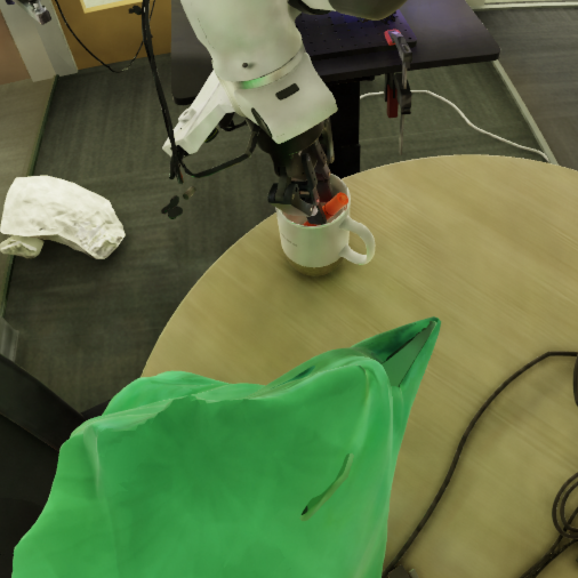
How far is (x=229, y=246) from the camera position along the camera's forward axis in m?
1.672

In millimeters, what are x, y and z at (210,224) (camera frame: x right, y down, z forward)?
(-239, -196, 1718)

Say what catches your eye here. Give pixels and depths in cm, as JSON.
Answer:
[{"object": "green bag", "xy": [154, 508], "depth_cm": 30.0}, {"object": "white bag", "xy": [75, 229], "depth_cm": 164.1}]

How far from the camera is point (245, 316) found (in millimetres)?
708

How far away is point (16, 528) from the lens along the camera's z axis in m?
0.608

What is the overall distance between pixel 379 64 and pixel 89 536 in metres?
0.851

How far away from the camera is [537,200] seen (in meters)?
0.765

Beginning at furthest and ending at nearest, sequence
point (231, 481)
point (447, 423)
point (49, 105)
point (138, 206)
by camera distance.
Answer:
point (49, 105), point (138, 206), point (447, 423), point (231, 481)

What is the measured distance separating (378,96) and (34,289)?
53.53 inches

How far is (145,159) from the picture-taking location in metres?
1.885

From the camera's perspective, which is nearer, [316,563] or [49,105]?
[316,563]

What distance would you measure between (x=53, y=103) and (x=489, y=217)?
6.388 ft

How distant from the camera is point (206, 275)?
74.3 cm

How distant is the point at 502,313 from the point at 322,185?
10.89 inches

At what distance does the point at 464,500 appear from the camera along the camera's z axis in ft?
1.876

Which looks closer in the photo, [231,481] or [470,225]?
[231,481]

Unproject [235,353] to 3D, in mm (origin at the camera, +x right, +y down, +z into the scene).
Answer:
(-63, 78, 683)

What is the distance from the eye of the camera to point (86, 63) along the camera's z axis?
2163 millimetres
